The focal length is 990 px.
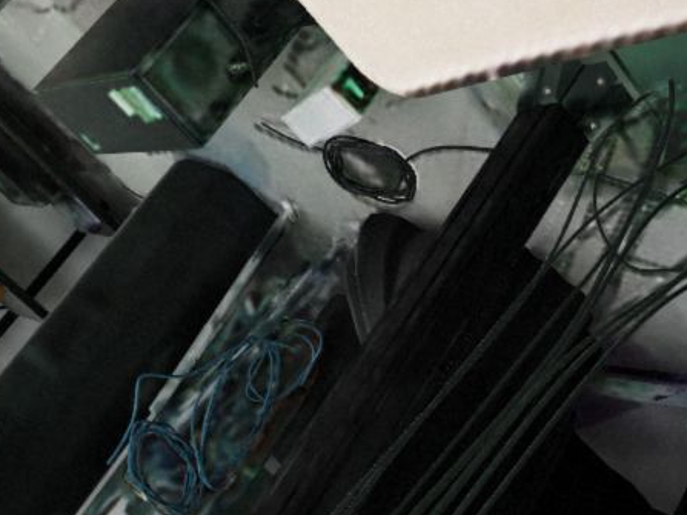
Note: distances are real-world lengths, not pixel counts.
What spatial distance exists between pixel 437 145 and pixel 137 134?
548 millimetres

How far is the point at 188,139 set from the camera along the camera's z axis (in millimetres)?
1519

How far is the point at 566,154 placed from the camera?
1374 mm

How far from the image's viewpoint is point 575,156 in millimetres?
1372

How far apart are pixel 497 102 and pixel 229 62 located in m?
0.44

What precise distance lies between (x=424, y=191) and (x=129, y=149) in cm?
60.5

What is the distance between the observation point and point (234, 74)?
5.126 ft

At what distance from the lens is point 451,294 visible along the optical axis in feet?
4.11

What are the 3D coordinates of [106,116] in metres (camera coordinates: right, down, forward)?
(-0.392, -0.234, 1.634)

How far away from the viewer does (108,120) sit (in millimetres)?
1647

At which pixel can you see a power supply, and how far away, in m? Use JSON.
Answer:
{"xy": [341, 80], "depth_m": 1.595}

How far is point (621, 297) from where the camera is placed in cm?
188.3

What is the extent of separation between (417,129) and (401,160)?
0.355 ft

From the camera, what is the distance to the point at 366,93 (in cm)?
161.3

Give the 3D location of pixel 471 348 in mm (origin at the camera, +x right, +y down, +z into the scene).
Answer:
(237, 169, 1846)

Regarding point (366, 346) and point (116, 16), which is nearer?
point (366, 346)

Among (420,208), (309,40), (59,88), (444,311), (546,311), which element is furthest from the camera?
(420,208)
